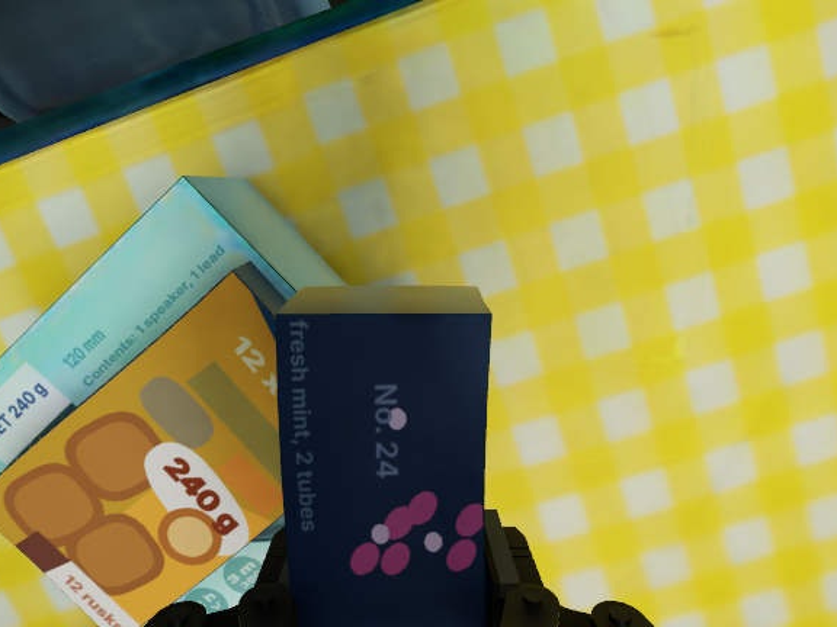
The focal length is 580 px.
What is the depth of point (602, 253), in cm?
33.7
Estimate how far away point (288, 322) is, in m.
0.13
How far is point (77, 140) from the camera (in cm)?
32.6
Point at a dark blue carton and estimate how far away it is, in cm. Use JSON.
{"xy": [401, 494], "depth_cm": 13.8}
